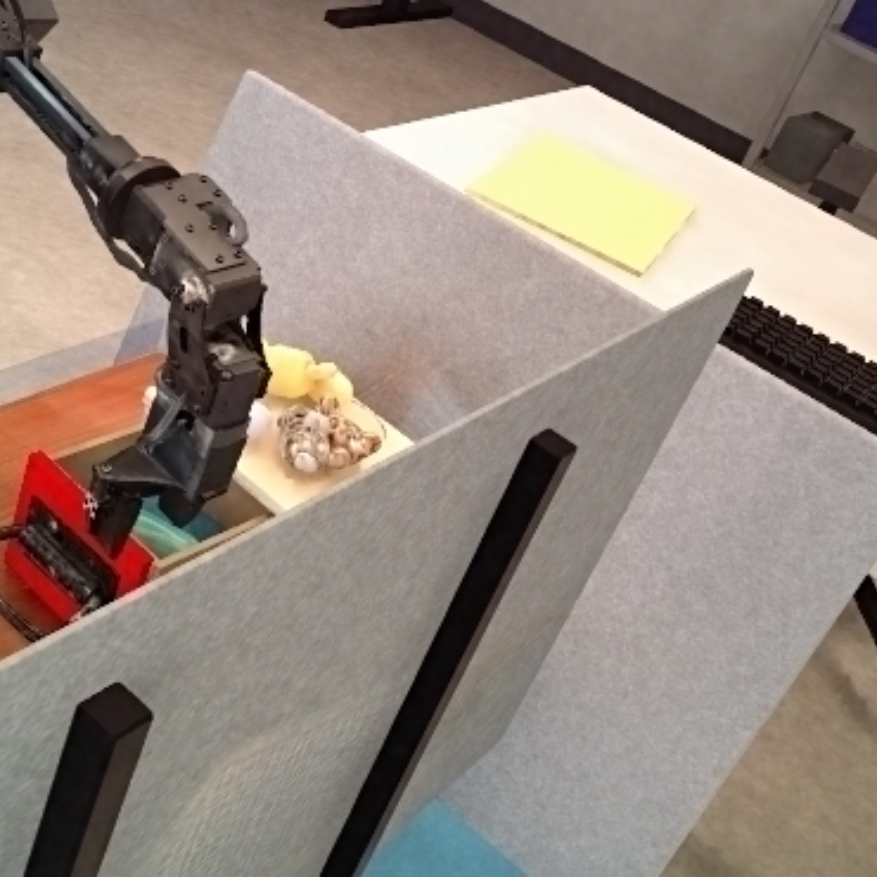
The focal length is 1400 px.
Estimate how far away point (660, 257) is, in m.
1.537
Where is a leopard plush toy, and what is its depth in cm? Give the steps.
Position in the image: (330, 430)
Opposite edges: (279, 452), (355, 423)
Size in pixels = sqrt((355 - 279)^2 + (452 - 423)^2) = 81 px
Physical size: about 5.5 cm
Distance = focal length * physical size / size in pixels = 1400 * 5.5 / 81 = 95.1 cm
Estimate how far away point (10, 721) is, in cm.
42.7
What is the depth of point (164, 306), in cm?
122.5
